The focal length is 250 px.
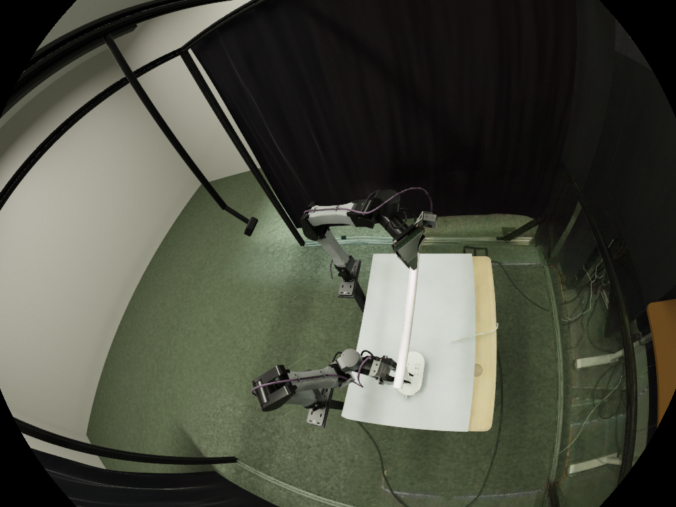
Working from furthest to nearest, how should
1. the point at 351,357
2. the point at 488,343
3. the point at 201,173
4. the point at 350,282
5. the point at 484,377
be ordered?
the point at 350,282
the point at 488,343
the point at 484,377
the point at 351,357
the point at 201,173

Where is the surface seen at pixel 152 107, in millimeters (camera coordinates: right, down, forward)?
(-405, -317, 375)

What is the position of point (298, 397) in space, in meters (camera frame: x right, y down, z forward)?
(-0.124, 0.454, 0.694)

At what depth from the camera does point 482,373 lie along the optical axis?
78.8cm

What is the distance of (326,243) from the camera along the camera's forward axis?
3.235 ft

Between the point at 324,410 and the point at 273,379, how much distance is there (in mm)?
364

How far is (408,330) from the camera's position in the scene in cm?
59.9

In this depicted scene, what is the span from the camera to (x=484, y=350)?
0.838 m

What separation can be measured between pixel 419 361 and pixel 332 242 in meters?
0.581

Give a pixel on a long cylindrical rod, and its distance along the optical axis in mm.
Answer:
(406, 360), 574 mm

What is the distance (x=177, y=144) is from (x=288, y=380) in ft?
2.122

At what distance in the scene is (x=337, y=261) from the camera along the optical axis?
1.070 metres

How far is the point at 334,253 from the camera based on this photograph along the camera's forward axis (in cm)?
102.8

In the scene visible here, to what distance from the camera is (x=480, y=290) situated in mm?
993

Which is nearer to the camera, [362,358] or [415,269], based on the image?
[415,269]

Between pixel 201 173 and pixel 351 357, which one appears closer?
pixel 201 173

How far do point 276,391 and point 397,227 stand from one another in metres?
0.554

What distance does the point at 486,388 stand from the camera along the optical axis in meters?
0.747
